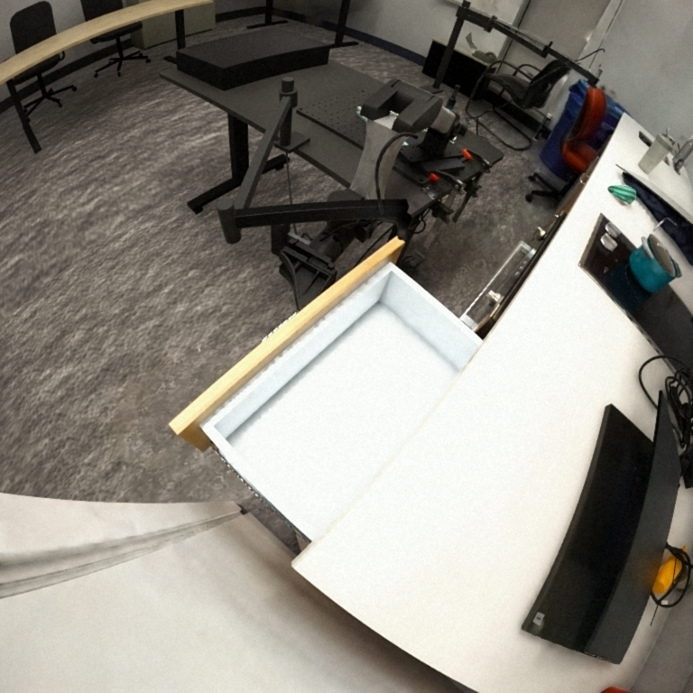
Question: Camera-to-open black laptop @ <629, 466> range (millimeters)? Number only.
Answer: 399

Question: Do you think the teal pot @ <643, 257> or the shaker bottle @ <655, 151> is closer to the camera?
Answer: teal pot

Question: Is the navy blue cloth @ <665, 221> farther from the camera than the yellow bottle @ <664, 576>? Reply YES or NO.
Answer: YES

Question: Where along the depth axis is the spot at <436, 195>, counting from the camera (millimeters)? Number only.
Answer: 783

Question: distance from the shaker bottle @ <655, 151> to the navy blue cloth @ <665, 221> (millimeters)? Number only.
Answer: 503

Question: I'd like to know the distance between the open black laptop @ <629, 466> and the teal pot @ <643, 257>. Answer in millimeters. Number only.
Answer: 472

